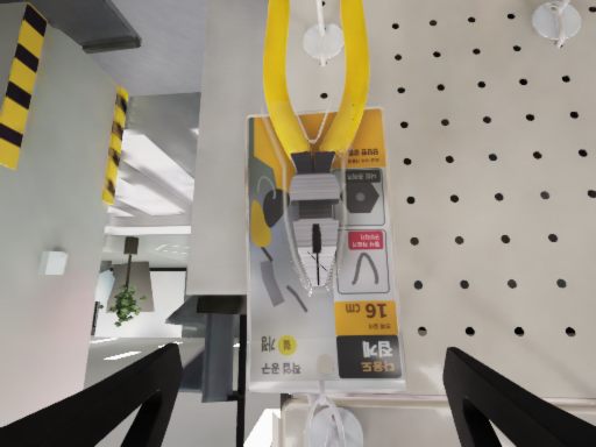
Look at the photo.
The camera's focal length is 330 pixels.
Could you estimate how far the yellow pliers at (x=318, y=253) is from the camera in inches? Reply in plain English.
Looks like 5.7 inches.
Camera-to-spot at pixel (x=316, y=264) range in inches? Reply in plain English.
5.7 inches from the camera.
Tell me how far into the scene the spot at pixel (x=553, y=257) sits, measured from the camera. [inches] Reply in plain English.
It's about 8.3 inches away.
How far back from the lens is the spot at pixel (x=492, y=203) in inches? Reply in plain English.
8.7 inches from the camera.
